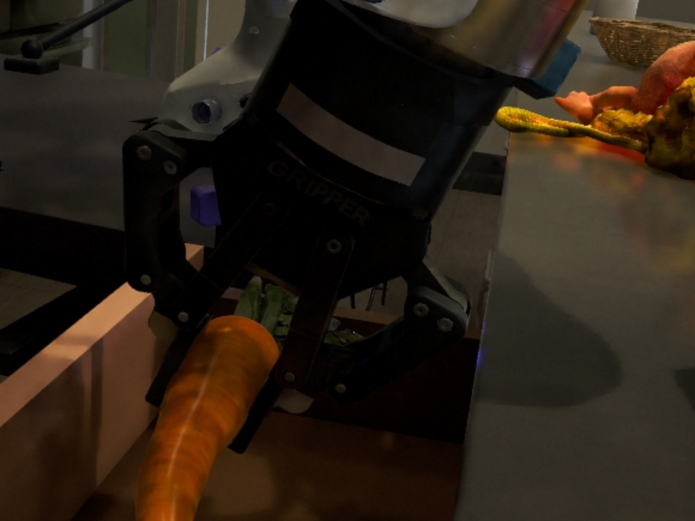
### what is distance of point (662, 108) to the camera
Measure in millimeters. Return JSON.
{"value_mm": 778}

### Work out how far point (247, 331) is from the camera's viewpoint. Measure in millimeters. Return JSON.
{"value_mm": 395}

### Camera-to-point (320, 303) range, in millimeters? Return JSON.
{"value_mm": 345}

